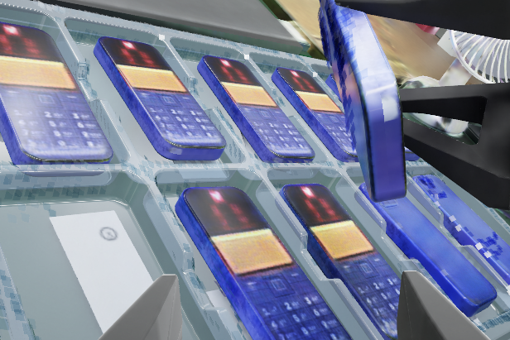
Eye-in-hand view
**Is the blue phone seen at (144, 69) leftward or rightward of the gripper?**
I'm going with left.

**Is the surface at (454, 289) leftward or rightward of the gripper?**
I'm going with right.

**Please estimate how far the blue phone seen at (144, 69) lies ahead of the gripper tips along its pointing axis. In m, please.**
About 0.317 metres along the axis.

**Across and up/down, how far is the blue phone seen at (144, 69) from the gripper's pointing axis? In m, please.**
Go 0.105 metres to the left and 0.089 metres down.

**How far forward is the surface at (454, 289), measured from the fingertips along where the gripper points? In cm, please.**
Estimated 22.9 centimetres.

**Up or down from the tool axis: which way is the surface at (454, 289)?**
In the gripper's frame, pointing straight at the surface at (454, 289) requires the gripper to move down.

